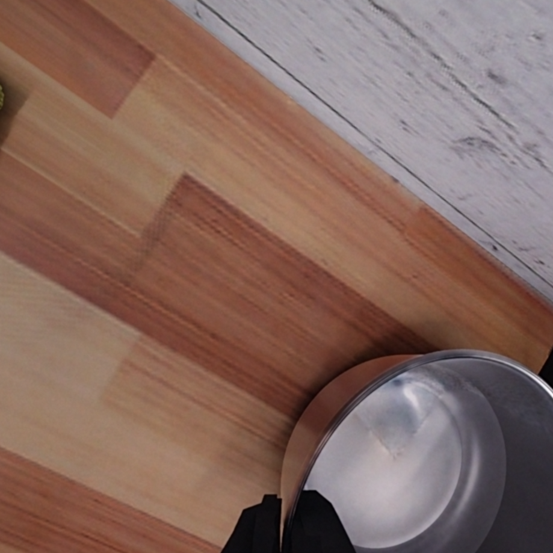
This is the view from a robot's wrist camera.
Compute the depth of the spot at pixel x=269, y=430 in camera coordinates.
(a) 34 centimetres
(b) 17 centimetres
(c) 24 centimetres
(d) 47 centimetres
(b) 17 centimetres
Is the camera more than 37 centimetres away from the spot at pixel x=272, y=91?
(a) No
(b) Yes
(a) No
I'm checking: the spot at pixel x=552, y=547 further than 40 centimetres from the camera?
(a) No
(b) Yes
(a) No
